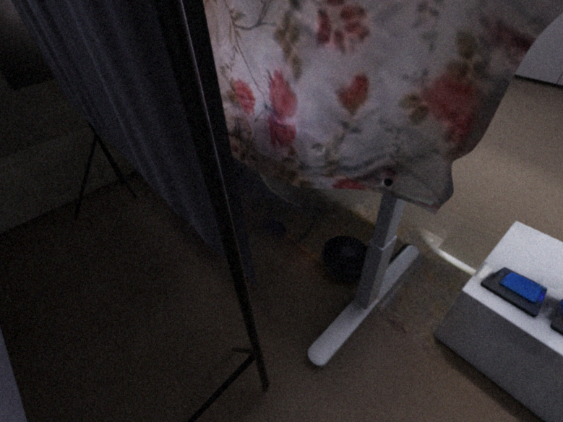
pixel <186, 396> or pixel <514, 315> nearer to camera pixel <514, 315>
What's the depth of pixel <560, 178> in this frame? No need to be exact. roughly 166 centimetres
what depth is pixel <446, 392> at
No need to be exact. roughly 98 centimetres
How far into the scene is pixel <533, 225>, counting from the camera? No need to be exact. roughly 144 centimetres
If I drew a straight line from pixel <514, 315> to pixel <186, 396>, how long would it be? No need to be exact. roughly 100 centimetres
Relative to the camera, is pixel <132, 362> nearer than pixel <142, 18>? nope
